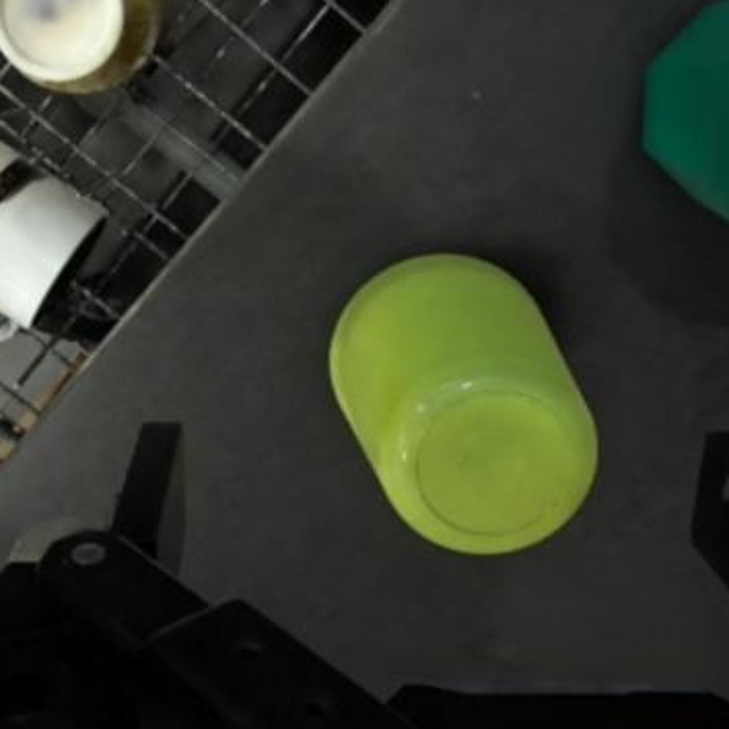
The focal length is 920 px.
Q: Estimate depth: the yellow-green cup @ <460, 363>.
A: 24.1cm
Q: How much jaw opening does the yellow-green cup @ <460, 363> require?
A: 6.1cm
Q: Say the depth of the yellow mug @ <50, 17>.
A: 43.1cm
